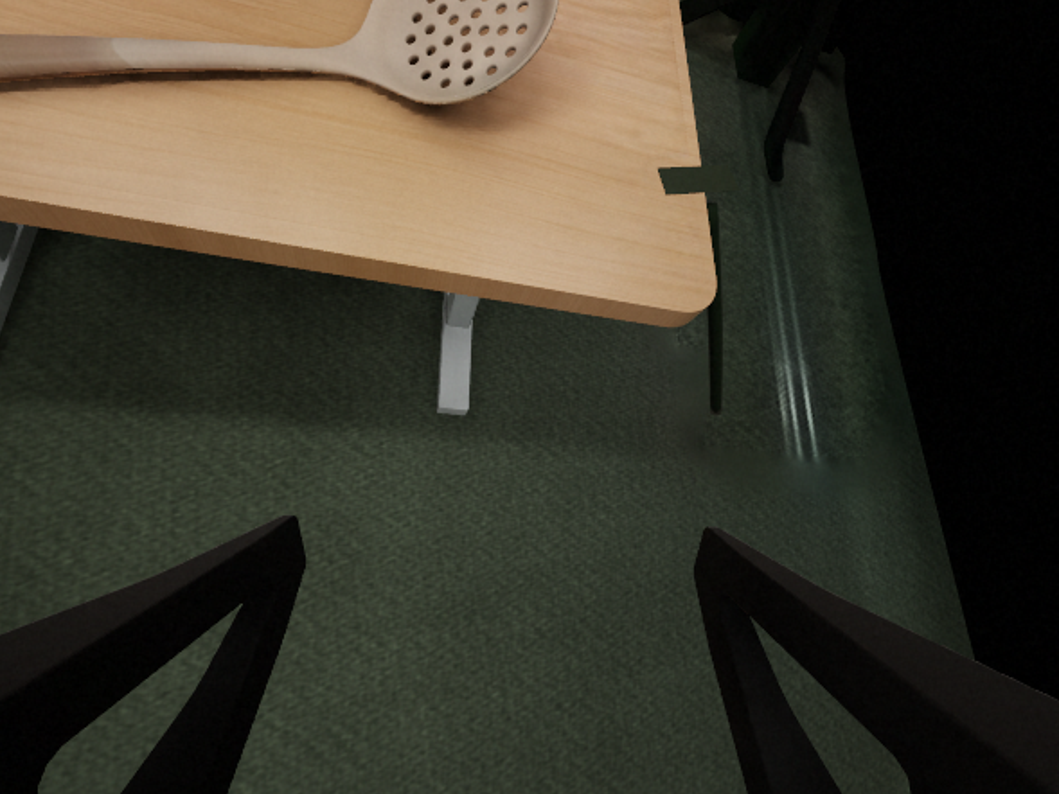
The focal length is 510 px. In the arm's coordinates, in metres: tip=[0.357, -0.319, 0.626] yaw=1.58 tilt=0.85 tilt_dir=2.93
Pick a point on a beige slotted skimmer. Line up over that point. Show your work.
Beige slotted skimmer: pixel (6, 54)
Spot straight below the gripper: (389, 588)
Offset right in the image ~ -0.192 m
Offset up in the image ~ 0.192 m
Image right, in the arm's axes = (cos(yaw), sin(yaw)) = (cos(1.58), sin(1.58)) = (-0.009, 1.000)
Image up, in the arm's axes = (-sin(yaw), cos(yaw)) = (-1.000, -0.009)
Move = offset right * image right + offset up * image up = -0.192 * (-0.009, 1.000) + 0.192 * (-1.000, -0.009) = (-0.190, -0.194) m
New position = tip + move = (0.357, -0.319) + (-0.190, -0.194) = (0.167, -0.513) m
Distance to move = sqrt((-0.190)**2 + (-0.194)**2) = 0.272 m
Already lined up (within 0.02 m)? 0.272 >= 0.02, so no
